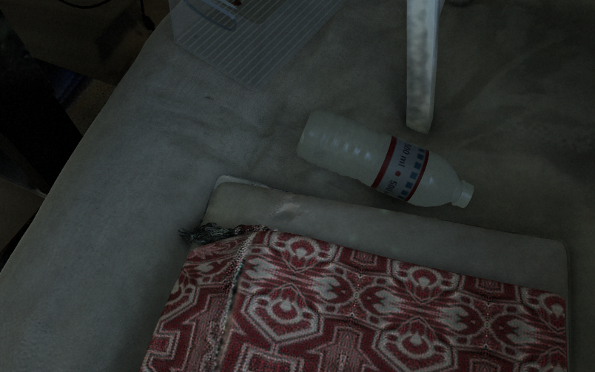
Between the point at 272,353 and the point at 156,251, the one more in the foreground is the point at 272,353.
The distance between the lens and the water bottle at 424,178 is 0.594 m.
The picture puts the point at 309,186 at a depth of 0.622 m.
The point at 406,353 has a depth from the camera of 0.431 m.
